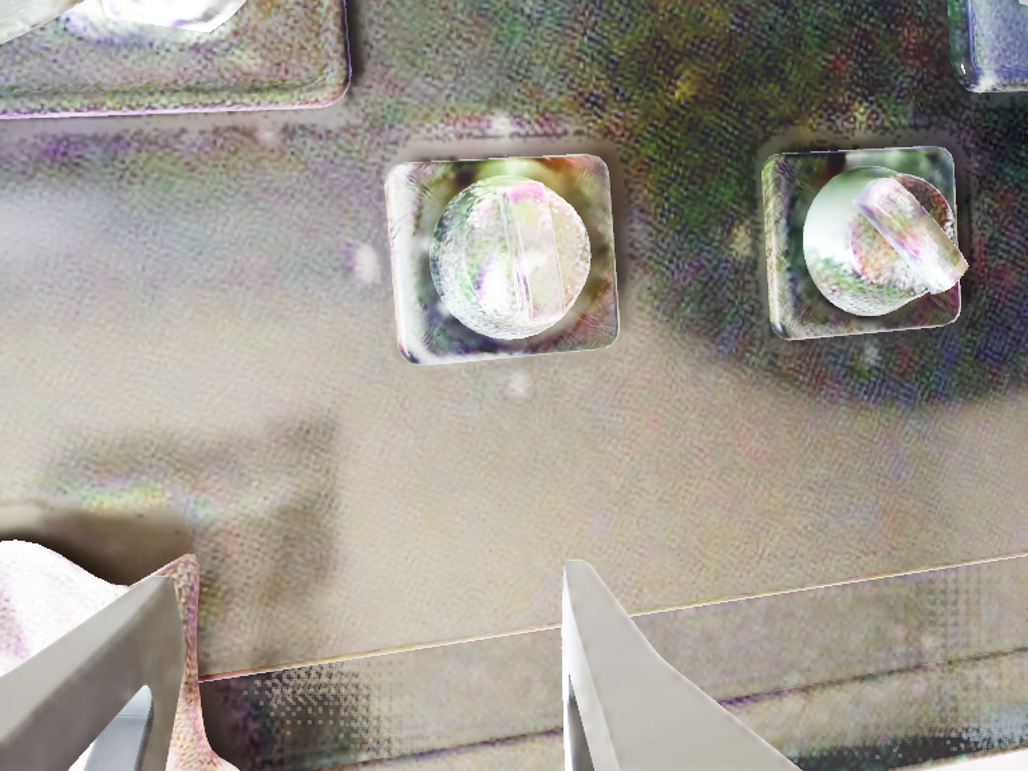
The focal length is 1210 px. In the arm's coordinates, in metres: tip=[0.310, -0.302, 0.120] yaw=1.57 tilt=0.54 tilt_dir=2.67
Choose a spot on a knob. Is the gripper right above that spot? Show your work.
Knob: pixel (862, 271)
Spot straight below the gripper: (290, 488)
Offset right in the image ≈ 0.133 m
Offset up in the image ≈ 0.050 m
Image right, in the arm's axes = (cos(yaw), sin(yaw)) = (cos(1.57), sin(1.57)) = (0.001, 1.000)
Image up, in the arm's axes = (-sin(yaw), cos(yaw)) = (-1.000, 0.001)
Move = offset right × image right + offset up × image up = 0.133 × (0.001, 1.000) + 0.050 × (-1.000, 0.001) = (-0.050, 0.133) m
Goal = tip + move = (0.310, -0.302) + (-0.050, 0.133) = (0.260, -0.169) m
Distance to move = √((-0.050)² + 0.133²) = 0.142 m
Lined up (within 0.02 m)? 0.142 ≥ 0.02, so no
